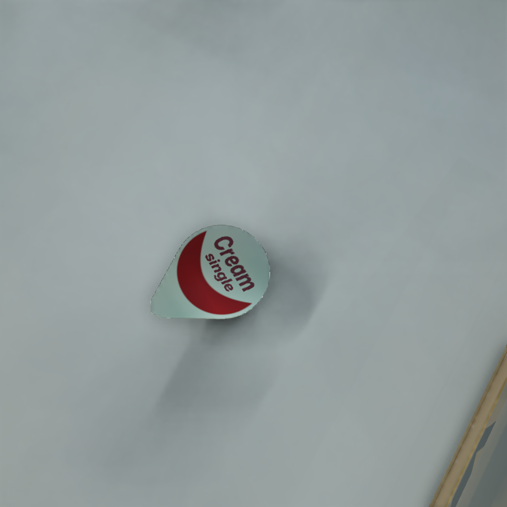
- Give me the width of the creamer cup seen at [236, 266], please.
- roughly 1.4 inches
- i need the depth for the creamer cup seen at [236, 266]
- roughly 12.3 inches
